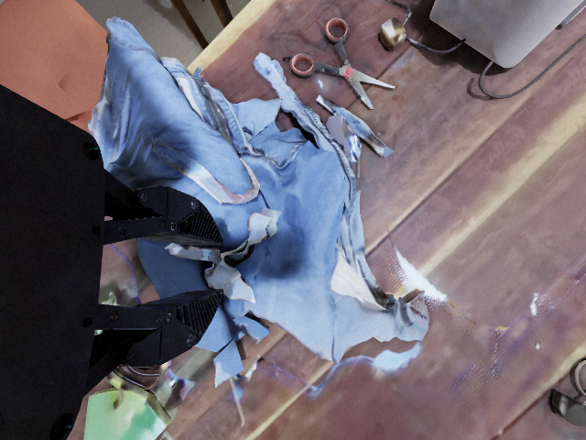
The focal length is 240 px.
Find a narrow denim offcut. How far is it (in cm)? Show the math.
Location: (362, 133)
Opposite edges: (324, 97), (389, 154)
Span in pixels = sqrt((389 - 324)^2 + (154 - 97)^2) = 86 px
True span: about 11.0 cm
Depth = focal length * true span / span in pixels = 240 * 11.0 / 86 = 30.7 cm
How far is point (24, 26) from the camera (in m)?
0.851
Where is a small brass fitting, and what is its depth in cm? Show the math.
Location: (387, 29)
Opposite edges: (384, 22), (400, 44)
Span in pixels = sqrt((400 - 384)^2 + (44 - 22)^2) = 27 px
True span: about 3.2 cm
Depth = focal length * true span / span in pixels = 240 * 3.2 / 27 = 28.4 cm
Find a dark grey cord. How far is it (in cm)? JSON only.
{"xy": [480, 82], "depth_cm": 26.8}
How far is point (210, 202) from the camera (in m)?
0.244
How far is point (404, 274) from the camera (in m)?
0.279
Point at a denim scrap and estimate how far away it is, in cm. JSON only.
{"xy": [264, 230], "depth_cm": 24.2}
